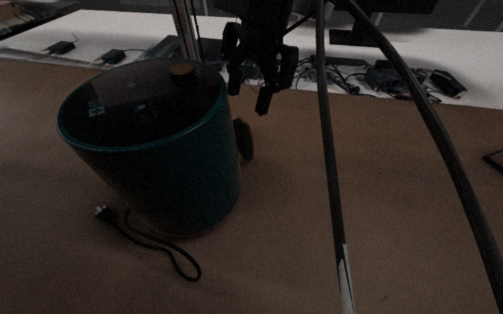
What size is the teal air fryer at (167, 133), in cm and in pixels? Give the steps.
Actual size ≈ 29.8 cm
Edge pixels: (106, 70), (235, 204)
Size in pixels = √((235 − 106)² + (204 − 70)²) = 186 px
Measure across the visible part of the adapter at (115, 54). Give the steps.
Actual size ≈ 8.9 cm
Edge pixels: (106, 61), (123, 50)
Size in pixels = √((123 − 106)² + (61 − 50)²) = 20 px
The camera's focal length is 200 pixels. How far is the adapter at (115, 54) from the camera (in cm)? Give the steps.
Distance = focal length × actual size / size in pixels = 200 × 8.9 / 20 = 89.0 cm
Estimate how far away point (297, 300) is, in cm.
32.8
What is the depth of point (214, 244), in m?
0.387
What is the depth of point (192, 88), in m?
0.269
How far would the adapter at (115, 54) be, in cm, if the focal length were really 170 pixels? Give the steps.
Distance = focal length × actual size / size in pixels = 170 × 8.9 / 20 = 75.7 cm
